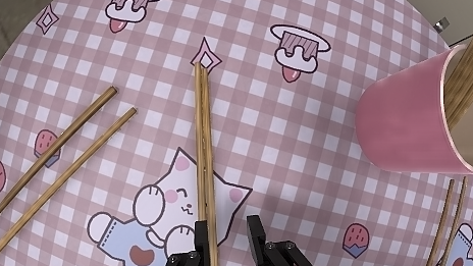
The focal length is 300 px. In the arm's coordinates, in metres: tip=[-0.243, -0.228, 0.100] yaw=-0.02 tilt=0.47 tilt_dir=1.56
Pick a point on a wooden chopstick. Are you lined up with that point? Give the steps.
Wooden chopstick: pixel (432, 255)
Going straight down, the gripper lands at: (222, 211)
Gap right in the picture ≈ 0.211 m
Gap up in the picture ≈ -0.075 m
Picture right, in the arm's axes = (cos(yaw), sin(yaw)) = (cos(-0.02), sin(-0.02)) = (1.000, -0.020)
Picture up, in the arm's axes = (-sin(yaw), cos(yaw)) = (0.020, 1.000)
Move = gap right * picture right + gap up * picture up = 0.211 * (1.000, -0.020) + (-0.075) * (0.020, 1.000) = (0.209, -0.079) m
Target = tip + move = (-0.243, -0.228) + (0.209, -0.079) = (-0.034, -0.307) m
Length of the move = sqrt(0.209^2 + (-0.079)^2) = 0.223 m
Lined up (within 0.02 m)? 0.223 >= 0.02, so no
